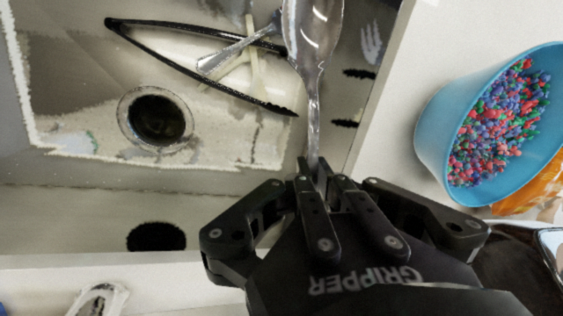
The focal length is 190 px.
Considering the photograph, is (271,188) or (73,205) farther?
(73,205)

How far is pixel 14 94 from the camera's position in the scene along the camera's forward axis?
0.274 m

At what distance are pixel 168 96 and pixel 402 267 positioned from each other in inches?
14.71

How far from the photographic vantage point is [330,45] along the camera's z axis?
0.146 m

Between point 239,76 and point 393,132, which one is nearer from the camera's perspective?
point 393,132

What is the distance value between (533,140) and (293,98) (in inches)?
13.11

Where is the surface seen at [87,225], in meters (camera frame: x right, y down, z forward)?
(-0.276, 0.096, 0.271)

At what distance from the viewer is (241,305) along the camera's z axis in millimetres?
295

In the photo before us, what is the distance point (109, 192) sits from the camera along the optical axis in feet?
1.122

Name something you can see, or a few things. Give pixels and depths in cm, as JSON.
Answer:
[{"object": "metal spoon", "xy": [309, 34], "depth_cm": 14.5}, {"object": "cream fork", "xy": [223, 73], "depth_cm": 31.9}, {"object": "blue bowl", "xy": [428, 139], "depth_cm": 21.7}, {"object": "silver metal fork", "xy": [205, 63], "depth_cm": 28.0}, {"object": "cream spoon", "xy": [260, 94], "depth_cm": 35.1}]

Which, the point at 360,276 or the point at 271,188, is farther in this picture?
the point at 271,188

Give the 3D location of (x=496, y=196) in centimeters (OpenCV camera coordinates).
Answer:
(27.2, 4.8, 24.1)

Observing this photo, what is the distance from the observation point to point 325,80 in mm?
350

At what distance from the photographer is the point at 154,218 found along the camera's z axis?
309 millimetres

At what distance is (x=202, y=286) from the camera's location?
0.876ft

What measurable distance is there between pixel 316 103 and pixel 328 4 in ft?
0.227

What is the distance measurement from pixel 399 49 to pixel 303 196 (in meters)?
0.206

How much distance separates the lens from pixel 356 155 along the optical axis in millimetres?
247
